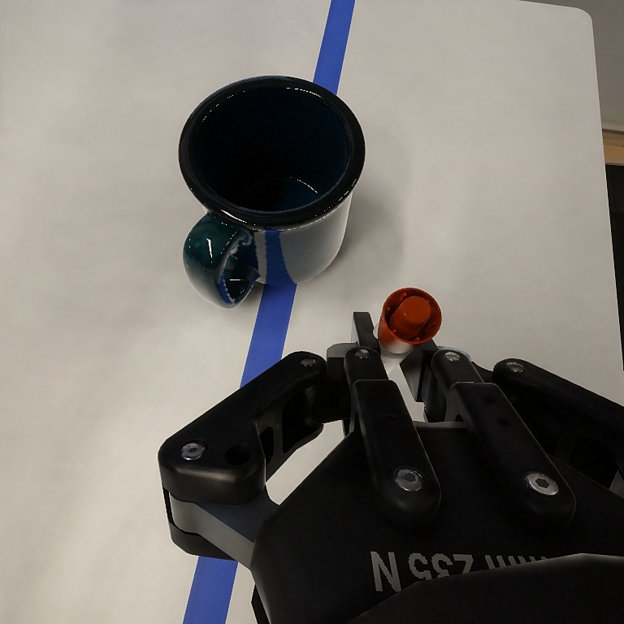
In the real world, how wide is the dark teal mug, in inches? 3.4 inches.
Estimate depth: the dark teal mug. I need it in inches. 7.8 inches.
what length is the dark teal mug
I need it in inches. 5.0 inches.
